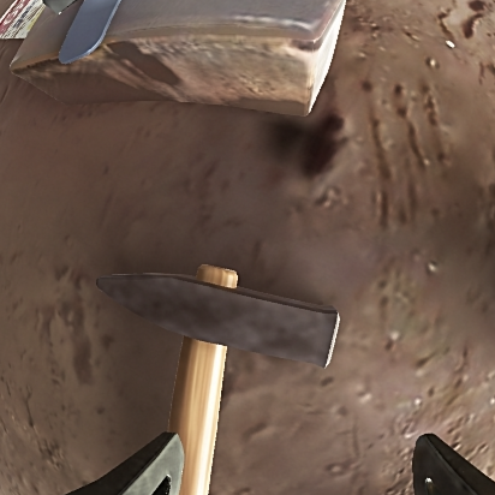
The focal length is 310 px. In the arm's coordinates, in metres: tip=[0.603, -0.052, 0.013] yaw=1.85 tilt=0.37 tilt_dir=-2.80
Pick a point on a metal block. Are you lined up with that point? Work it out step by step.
Metal block: pixel (202, 33)
Where the gripper would land: (300, 364)
Error right in the picture ≈ -0.052 m
Error up in the picture ≈ 0.174 m
Picture right, in the arm's axes = (cos(yaw), sin(yaw)) = (cos(1.85), sin(1.85)) = (-0.276, 0.961)
Picture up, in the arm's axes = (-sin(yaw), cos(yaw)) = (-0.961, -0.276)
Move = error right · picture right + error up · picture up = -0.052 · (-0.276, 0.961) + 0.174 · (-0.961, -0.276) = (-0.153, -0.098) m
New position = tip + move = (0.603, -0.052) + (-0.153, -0.098) = (0.450, -0.150) m
Distance to move = √((-0.153)² + (-0.098)²) = 0.182 m
Lined up (within 0.02 m)? 0.182 ≥ 0.02, so no
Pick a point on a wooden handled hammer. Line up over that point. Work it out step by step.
Wooden handled hammer: pixel (250, 322)
Where the gripper would land: (300, 364)
Error right in the picture ≈ -0.027 m
Error up in the picture ≈ 0.033 m
Picture right, in the arm's axes = (cos(yaw), sin(yaw)) = (cos(1.85), sin(1.85)) = (-0.276, 0.961)
Picture up, in the arm's axes = (-sin(yaw), cos(yaw)) = (-0.961, -0.276)
Move = error right · picture right + error up · picture up = -0.027 · (-0.276, 0.961) + 0.033 · (-0.961, -0.276) = (-0.024, -0.035) m
New position = tip + move = (0.603, -0.052) + (-0.024, -0.035) = (0.579, -0.087) m
Distance to move = √((-0.024)² + (-0.035)²) = 0.042 m
Lined up before the move (within 0.02 m)? 0.042 ≥ 0.02, so no
